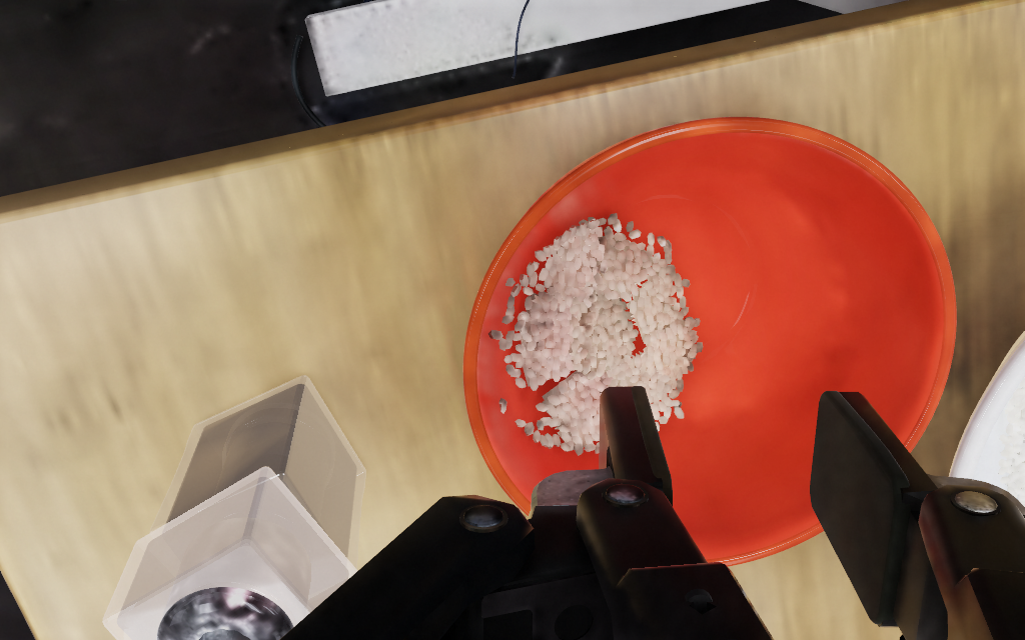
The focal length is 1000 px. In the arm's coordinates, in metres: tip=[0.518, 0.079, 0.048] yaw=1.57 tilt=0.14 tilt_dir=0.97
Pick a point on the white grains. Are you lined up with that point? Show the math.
White grains: at (578, 261)
Where the gripper would land: (631, 264)
Offset right in the image ≈ -0.015 m
Offset up in the image ≈ 0.003 m
Image right, in the arm's axes = (cos(yaw), sin(yaw)) = (cos(1.57), sin(1.57)) = (0.001, 1.000)
Image up, in the arm's axes = (-sin(yaw), cos(yaw)) = (-1.000, 0.001)
Move = offset right × image right + offset up × image up = -0.015 × (0.001, 1.000) + 0.003 × (-1.000, 0.001) = (-0.003, -0.015) m
Goal = tip + move = (0.518, 0.079) + (-0.003, -0.015) = (0.515, 0.064) m
Distance to move = √((-0.003)² + (-0.015)²) = 0.015 m
Lined up (within 0.02 m)? 0.015 < 0.02, so yes
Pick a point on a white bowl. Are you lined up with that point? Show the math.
White bowl: at (984, 460)
Where the gripper would land: (631, 264)
Offset right in the image ≈ 0.105 m
Offset up in the image ≈ -0.063 m
Image right, in the arm's axes = (cos(yaw), sin(yaw)) = (cos(1.57), sin(1.57)) = (0.001, 1.000)
Image up, in the arm's axes = (-sin(yaw), cos(yaw)) = (-1.000, 0.001)
Move = offset right × image right + offset up × image up = 0.105 × (0.001, 1.000) + (-0.063) × (-1.000, 0.001) = (0.063, 0.105) m
Goal = tip + move = (0.518, 0.079) + (0.063, 0.105) = (0.581, 0.184) m
Distance to move = √(0.063² + 0.105²) = 0.122 m
Lined up (within 0.02 m)? 0.122 ≥ 0.02, so no
